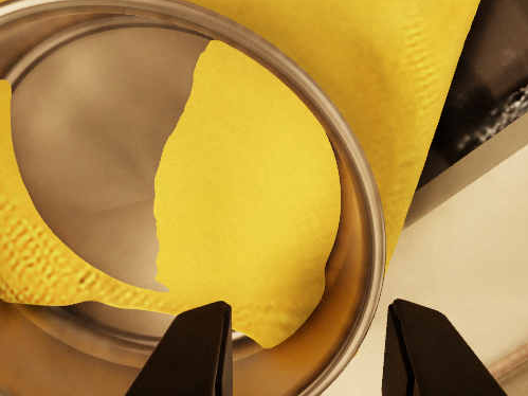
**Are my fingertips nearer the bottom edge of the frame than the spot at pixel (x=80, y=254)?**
yes

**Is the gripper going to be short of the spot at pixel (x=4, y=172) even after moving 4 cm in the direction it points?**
no

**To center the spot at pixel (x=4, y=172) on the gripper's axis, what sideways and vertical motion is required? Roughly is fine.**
left: 7 cm; up: 3 cm

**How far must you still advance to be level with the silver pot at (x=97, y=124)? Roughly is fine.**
about 2 cm

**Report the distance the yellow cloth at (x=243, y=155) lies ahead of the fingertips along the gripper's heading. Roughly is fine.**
about 2 cm

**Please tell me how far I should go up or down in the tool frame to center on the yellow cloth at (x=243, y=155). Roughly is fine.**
up: 3 cm

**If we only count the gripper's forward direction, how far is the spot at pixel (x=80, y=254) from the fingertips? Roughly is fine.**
about 2 cm

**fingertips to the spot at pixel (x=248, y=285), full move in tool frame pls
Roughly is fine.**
left: 1 cm; up: 0 cm; forward: 2 cm

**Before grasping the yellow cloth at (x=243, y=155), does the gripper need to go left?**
yes

